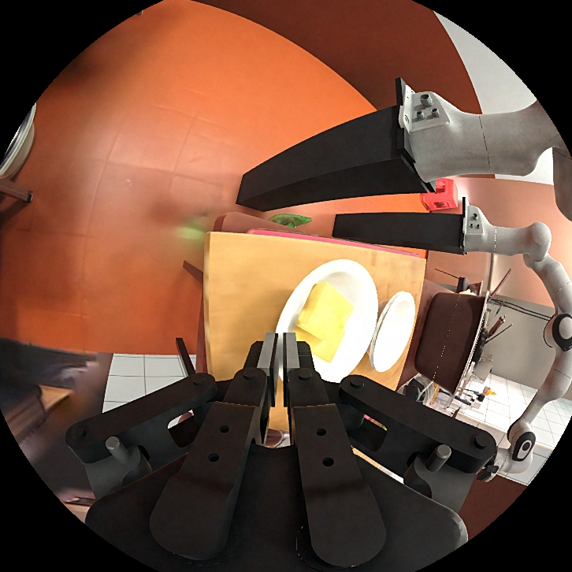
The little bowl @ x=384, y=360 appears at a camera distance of 22.9 cm.
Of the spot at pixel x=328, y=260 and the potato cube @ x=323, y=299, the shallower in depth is the potato cube @ x=323, y=299.
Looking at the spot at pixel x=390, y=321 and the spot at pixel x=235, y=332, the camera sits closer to the spot at pixel x=235, y=332.
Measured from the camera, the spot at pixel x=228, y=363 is 14.8 cm away.
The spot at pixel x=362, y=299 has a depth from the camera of 15.9 cm.
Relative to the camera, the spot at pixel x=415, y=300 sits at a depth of 33.0 cm.
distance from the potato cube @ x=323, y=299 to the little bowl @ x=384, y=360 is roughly 16.2 cm
